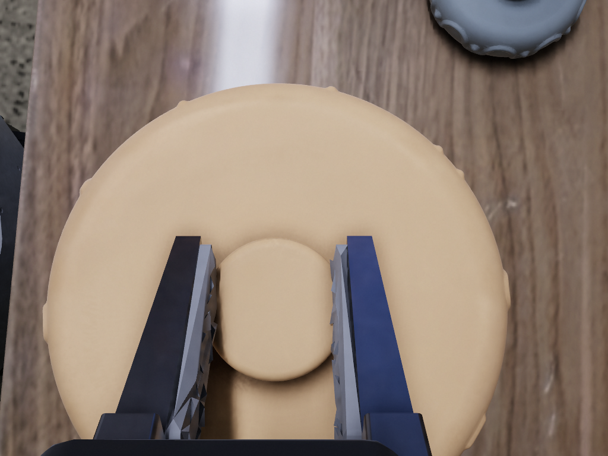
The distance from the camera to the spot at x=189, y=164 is 130 mm.
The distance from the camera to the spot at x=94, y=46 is 257 mm.
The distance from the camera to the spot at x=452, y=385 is 126 mm.
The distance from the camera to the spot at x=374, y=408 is 89 mm.
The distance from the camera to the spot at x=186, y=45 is 257 mm.
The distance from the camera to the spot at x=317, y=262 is 119 mm.
